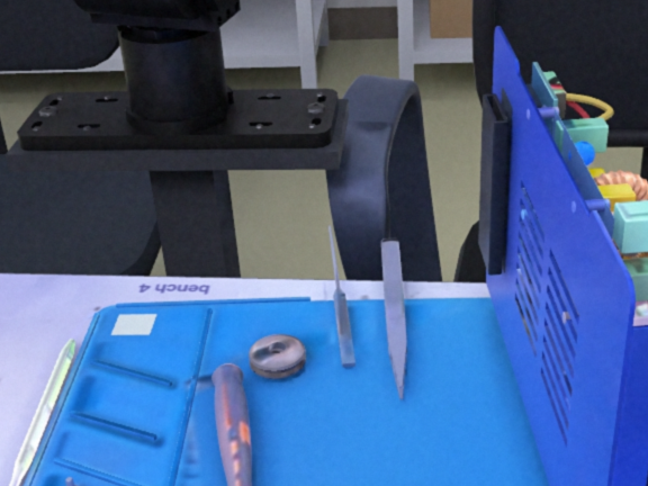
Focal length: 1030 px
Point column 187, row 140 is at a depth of 64.0 cm.
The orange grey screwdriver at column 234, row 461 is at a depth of 38.3 cm.
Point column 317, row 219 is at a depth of 203.1 cm.
